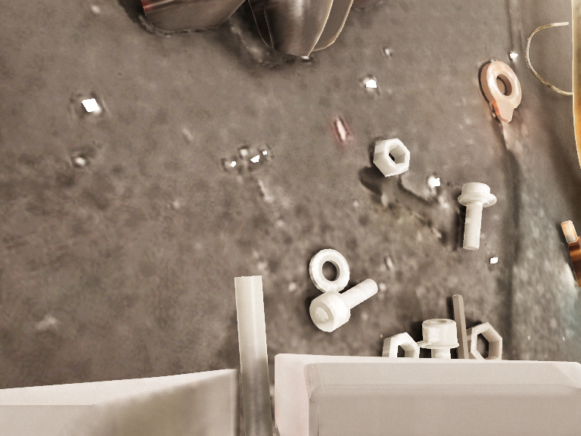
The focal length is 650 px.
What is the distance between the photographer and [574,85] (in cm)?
23.9

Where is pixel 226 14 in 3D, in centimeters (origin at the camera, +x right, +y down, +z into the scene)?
(-1.7, -5.5, 17.4)

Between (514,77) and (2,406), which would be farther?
(514,77)

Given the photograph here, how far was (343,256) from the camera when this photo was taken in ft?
0.598

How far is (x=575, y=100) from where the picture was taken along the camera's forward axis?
0.237 meters

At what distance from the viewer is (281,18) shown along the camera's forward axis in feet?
0.557

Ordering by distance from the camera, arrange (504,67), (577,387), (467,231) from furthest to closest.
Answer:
(504,67)
(467,231)
(577,387)

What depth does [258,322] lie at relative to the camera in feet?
0.364

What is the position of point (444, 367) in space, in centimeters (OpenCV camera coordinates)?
(0.9, 0.9, 3.9)

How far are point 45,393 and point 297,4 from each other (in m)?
0.137

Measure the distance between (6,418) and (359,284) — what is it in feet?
0.479

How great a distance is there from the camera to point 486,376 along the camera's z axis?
1.48 inches

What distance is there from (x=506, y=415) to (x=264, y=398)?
78 millimetres

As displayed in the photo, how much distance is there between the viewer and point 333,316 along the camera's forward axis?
167mm

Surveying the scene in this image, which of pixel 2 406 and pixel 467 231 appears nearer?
pixel 2 406

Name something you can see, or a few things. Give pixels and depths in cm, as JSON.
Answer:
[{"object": "small silver bolt", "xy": [480, 200], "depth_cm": 20.6}, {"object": "thin wire ring", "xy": [545, 83], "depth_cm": 24.7}, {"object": "copper washer", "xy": [503, 107], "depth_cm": 23.3}, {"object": "short silver bolt", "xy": [330, 307], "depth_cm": 16.7}, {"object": "long bolt", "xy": [252, 386], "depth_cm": 11.0}, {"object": "small washer", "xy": [337, 287], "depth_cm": 17.9}]

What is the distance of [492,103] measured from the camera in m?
0.234
